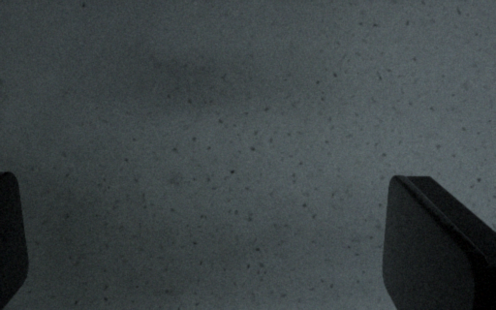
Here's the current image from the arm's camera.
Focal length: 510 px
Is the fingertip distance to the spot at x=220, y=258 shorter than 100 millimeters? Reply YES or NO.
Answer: NO
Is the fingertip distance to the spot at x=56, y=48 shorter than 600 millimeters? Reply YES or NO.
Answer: YES
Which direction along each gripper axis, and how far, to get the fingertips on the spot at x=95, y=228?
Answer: left by 90 millimeters, down by 95 millimeters, forward by 210 millimeters
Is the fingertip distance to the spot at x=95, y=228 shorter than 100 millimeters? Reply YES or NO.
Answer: NO
